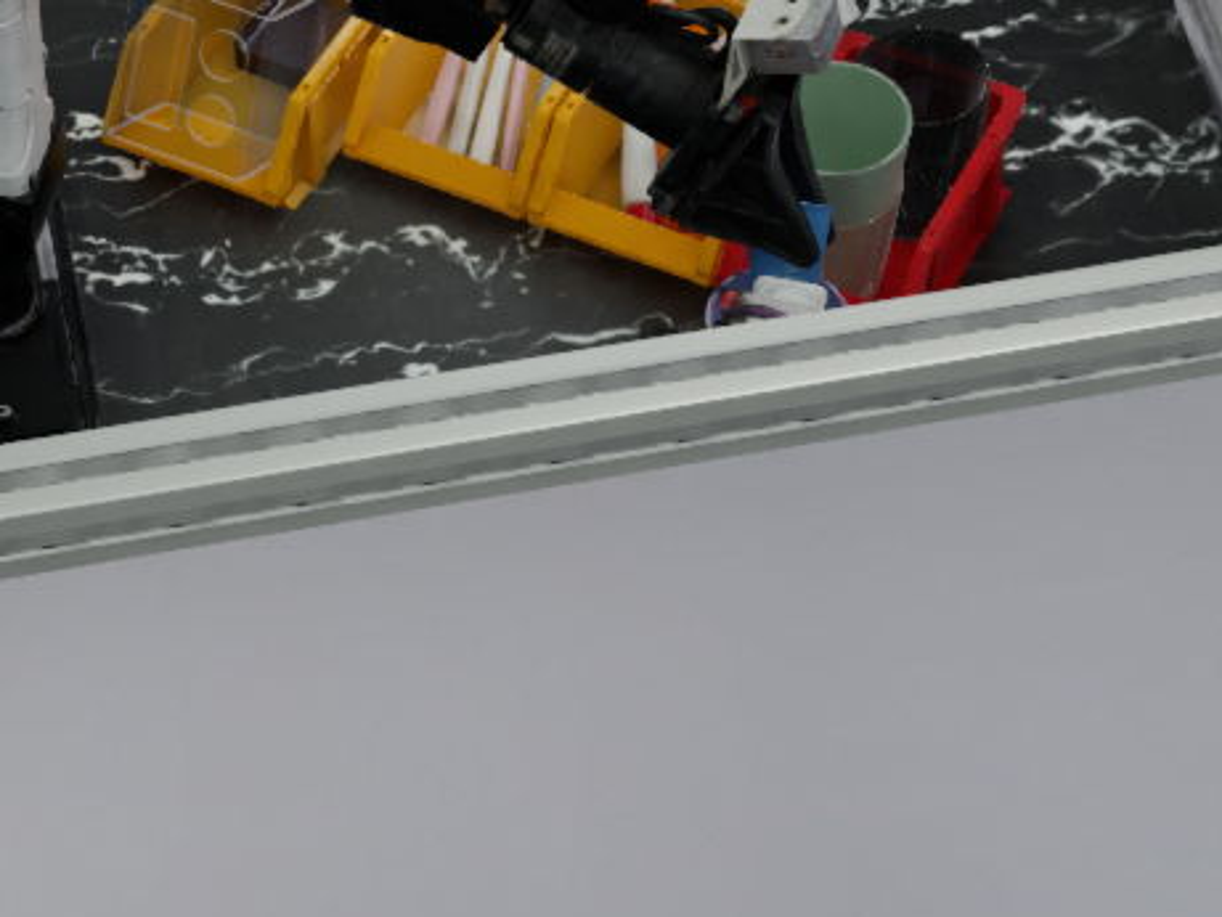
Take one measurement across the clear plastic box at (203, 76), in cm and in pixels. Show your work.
Actual size ≈ 10.1 cm
Endpoints: (119, 60), (291, 93)
Apparent size = √((291 - 119)² + (93 - 60)²) = 175 px
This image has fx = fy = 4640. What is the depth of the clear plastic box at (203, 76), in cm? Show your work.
Distance from the camera = focal length × actual size / apparent size = 4640 × 10.1 / 175 = 267.8 cm
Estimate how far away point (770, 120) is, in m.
2.388
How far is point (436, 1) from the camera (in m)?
2.374
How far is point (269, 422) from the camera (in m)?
1.422
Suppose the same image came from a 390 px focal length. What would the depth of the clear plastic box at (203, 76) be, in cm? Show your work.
Distance from the camera = focal length × actual size / apparent size = 390 × 10.1 / 175 = 22.5 cm
